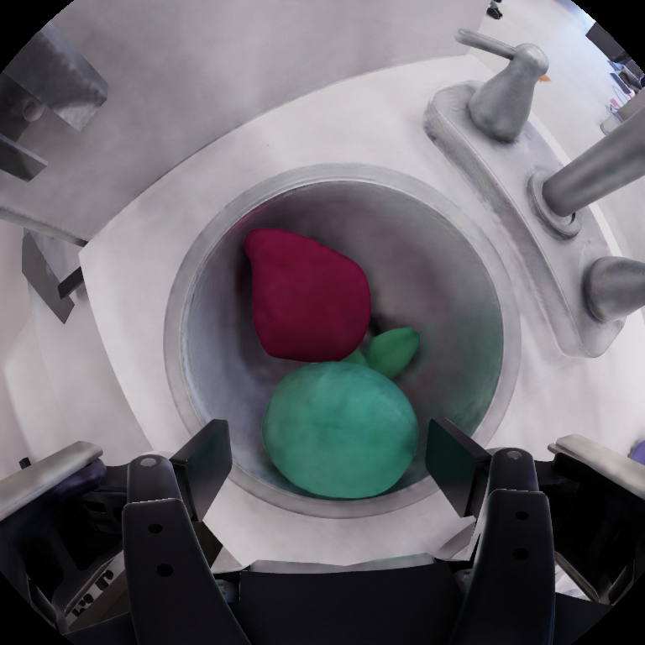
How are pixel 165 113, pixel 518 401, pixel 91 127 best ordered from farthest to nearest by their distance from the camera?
1. pixel 518 401
2. pixel 165 113
3. pixel 91 127

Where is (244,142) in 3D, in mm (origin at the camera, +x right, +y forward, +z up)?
(-39, 118, 91)

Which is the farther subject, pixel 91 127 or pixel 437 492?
pixel 437 492

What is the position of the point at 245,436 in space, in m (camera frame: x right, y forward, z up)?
(-0.039, 0.130, -0.057)

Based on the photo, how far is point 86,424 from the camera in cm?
56.5

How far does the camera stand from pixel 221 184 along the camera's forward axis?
117 millimetres

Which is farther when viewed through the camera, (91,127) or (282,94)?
(282,94)

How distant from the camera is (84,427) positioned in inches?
22.25

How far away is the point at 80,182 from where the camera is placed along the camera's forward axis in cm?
8.5

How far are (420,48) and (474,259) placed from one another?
14.1cm

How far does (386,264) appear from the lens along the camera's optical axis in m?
0.158

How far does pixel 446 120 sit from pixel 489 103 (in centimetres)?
2.3

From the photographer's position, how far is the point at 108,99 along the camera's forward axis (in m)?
0.061

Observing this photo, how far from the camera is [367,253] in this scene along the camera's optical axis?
158mm

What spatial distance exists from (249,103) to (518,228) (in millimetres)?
141

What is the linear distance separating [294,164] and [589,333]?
6.33 inches

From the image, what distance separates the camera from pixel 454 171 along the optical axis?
0.112 meters
